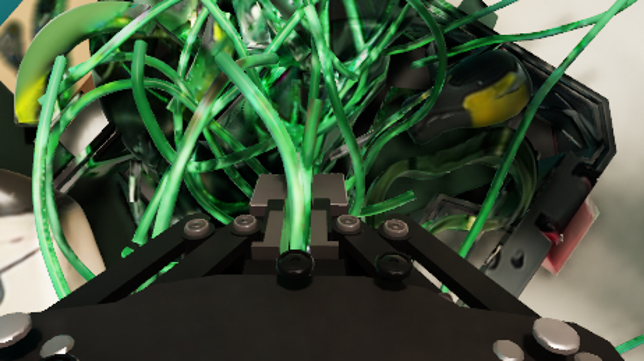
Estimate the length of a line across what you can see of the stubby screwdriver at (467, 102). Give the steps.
True size ≈ 3.1 cm
Opposite edges: (457, 64), (475, 127)
Size in pixels = √((475 - 457)² + (127 - 64)²) = 66 px
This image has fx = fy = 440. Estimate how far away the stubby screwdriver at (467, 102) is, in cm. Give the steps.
Depth = focal length · true size / size in pixels = 440 · 3.1 / 66 = 20.7 cm
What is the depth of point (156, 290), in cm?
6.9
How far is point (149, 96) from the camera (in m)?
0.21
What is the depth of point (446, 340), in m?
0.06
